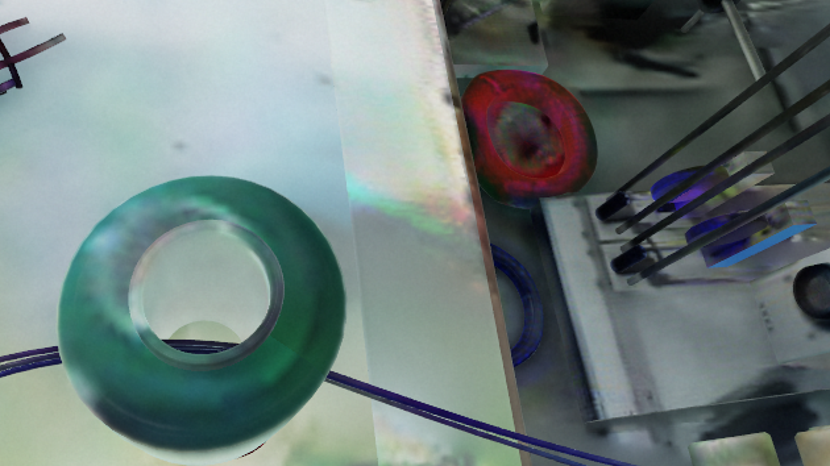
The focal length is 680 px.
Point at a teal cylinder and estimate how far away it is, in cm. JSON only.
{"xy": [182, 262], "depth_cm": 13.5}
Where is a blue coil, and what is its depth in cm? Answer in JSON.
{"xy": [525, 288], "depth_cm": 117.0}
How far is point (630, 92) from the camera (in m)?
1.431
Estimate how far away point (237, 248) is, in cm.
13.1
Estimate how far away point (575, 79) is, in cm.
141.0
